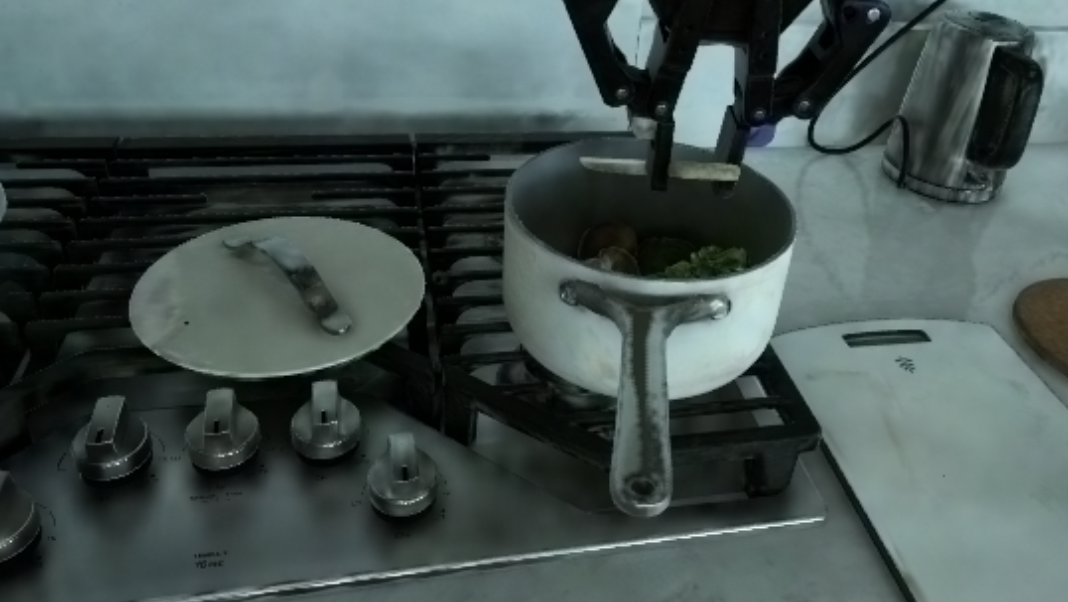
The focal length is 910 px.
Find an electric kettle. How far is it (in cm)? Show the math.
Pixel: (983, 94)
Endpoints: (943, 186), (1000, 16)
Span in the image = √((1000 − 943)² + (186 − 16)²) = 179 px
True span ≈ 19.3 cm
Depth = focal length × true span ÷ span in the image = 910 × 19.3 ÷ 179 = 98.1 cm
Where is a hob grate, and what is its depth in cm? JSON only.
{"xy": [8, 436], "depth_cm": 56.6}
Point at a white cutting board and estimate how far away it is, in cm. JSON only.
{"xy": [1023, 573], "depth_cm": 56.7}
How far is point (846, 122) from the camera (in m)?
1.12
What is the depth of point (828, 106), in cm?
110.6
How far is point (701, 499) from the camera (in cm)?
60.5
